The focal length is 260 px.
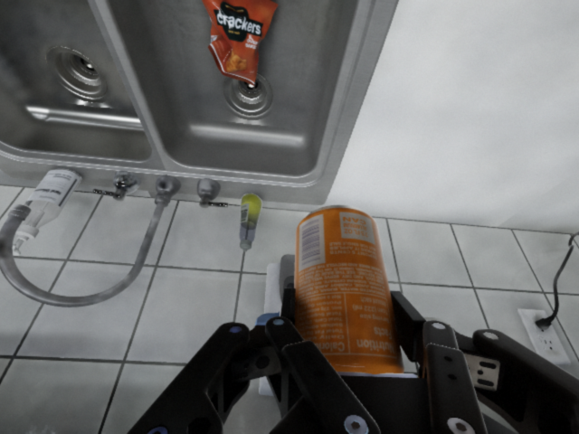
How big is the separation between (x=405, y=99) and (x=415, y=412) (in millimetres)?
510

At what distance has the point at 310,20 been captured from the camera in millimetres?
483

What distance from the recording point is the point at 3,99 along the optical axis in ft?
1.966

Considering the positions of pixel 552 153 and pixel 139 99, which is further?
pixel 552 153

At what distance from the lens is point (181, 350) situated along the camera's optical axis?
0.541 m

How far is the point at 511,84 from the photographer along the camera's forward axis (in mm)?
441

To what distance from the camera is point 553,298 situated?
68.8cm

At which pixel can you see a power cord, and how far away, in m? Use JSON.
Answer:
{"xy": [567, 257], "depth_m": 0.658}

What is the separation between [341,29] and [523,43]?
0.901 feet

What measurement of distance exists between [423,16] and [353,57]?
0.344 ft

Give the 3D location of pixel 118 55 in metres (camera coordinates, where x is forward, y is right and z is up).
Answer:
(0.431, -0.278, 0.264)

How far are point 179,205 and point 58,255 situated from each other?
0.289 metres

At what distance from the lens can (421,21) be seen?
37.2cm

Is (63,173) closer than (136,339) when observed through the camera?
No

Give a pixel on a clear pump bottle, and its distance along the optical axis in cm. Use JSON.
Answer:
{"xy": [47, 203], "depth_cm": 59.2}

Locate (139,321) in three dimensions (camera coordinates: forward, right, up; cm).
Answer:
(56.4, -31.9, -22.3)

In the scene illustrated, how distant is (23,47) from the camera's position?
0.547 meters

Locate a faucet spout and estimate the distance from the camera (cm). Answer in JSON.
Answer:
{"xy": [9, 233], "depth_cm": 42.4}

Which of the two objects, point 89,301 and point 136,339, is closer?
point 89,301

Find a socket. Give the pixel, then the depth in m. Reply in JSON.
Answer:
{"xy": [543, 339], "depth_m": 0.618}

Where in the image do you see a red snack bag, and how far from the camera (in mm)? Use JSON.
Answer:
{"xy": [235, 17], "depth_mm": 439}

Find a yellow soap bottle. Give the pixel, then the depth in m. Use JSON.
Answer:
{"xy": [247, 202], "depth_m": 0.680}

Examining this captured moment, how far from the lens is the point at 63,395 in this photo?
1.587ft
